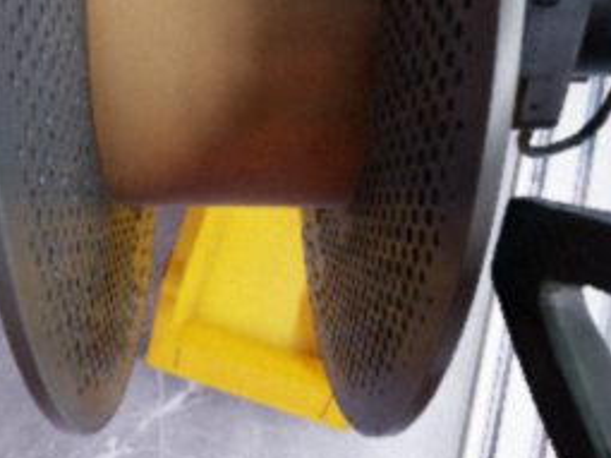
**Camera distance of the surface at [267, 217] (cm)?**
40.6 centimeters

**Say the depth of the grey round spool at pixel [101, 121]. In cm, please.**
12.5 centimeters

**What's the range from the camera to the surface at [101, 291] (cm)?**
14.1 centimeters

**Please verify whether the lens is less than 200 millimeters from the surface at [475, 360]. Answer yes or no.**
no

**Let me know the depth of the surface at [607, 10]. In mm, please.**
203 millimeters

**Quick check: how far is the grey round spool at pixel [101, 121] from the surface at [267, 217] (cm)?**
28.2 centimeters

